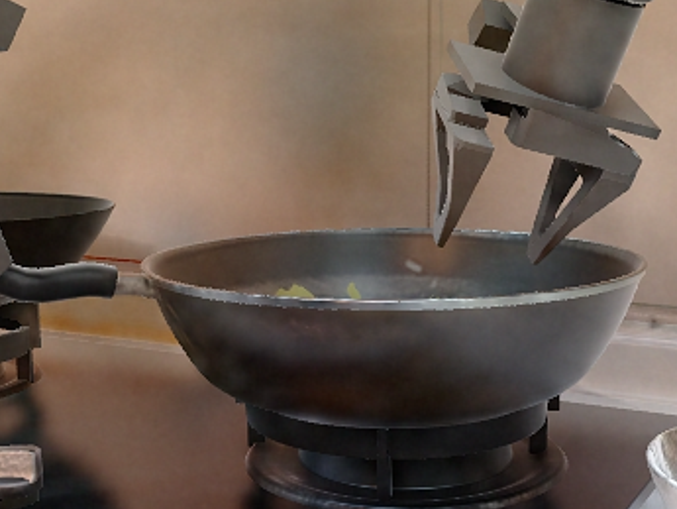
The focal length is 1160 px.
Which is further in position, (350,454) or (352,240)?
(352,240)

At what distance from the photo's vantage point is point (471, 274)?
85.3 centimetres

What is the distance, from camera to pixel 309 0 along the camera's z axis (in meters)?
1.05

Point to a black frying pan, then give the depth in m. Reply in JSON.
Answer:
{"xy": [330, 360], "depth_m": 0.597}

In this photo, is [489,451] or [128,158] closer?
[489,451]

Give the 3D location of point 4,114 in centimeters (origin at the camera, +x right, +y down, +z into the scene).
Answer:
(-35.4, -14.8, 124.2)

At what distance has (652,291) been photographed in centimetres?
94.1

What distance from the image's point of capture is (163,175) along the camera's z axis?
1.16m

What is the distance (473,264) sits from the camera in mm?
855

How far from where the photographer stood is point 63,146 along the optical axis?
1211mm

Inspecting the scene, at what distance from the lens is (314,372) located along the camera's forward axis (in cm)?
60.5

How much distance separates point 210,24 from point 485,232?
39.5 cm

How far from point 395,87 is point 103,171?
0.34m

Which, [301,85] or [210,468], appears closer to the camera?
[210,468]

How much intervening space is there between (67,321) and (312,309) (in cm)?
68.7

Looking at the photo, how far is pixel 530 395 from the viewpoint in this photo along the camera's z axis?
63.5 cm

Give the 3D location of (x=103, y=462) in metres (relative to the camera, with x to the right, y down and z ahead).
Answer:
(-0.154, 0.136, 0.761)

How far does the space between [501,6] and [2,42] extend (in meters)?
0.28
